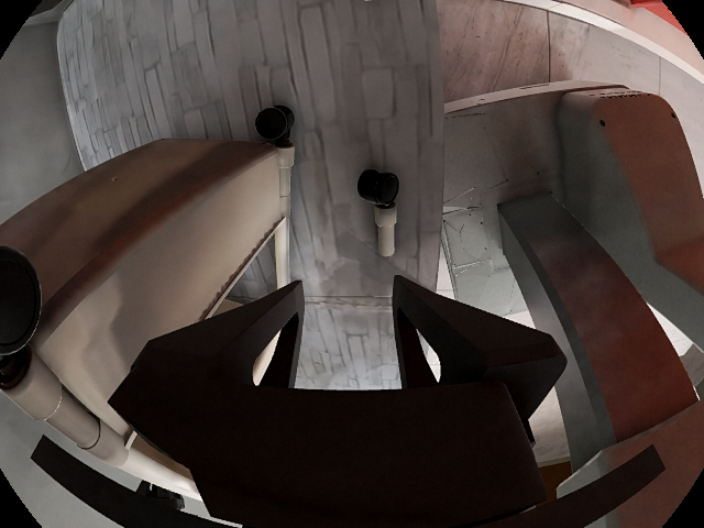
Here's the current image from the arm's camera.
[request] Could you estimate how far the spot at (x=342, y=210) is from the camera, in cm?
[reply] about 28.1 cm
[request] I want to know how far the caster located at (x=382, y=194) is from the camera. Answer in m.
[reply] about 0.224 m
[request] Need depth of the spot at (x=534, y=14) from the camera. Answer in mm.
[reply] about 380 mm
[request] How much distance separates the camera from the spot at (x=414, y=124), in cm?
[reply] about 21.8 cm
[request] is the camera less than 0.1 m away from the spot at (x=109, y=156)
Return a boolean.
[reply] false
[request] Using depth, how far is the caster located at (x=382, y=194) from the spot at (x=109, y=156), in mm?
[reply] about 388 mm
